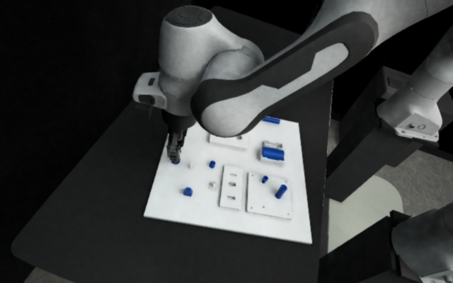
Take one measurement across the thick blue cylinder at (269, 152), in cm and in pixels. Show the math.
Actual size ≈ 6.0 cm
Edge pixels: (261, 151), (283, 156)
Apparent size = √((283 − 261)² + (156 − 151)²) = 23 px
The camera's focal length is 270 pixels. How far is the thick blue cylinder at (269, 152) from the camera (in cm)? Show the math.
Depth = focal length × actual size ÷ apparent size = 270 × 6.0 ÷ 23 = 70.4 cm
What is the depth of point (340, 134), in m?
2.02
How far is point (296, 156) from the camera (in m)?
0.78
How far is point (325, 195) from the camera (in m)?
1.33
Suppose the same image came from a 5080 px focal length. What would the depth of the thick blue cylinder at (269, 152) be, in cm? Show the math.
Depth = focal length × actual size ÷ apparent size = 5080 × 6.0 ÷ 23 = 1325.2 cm
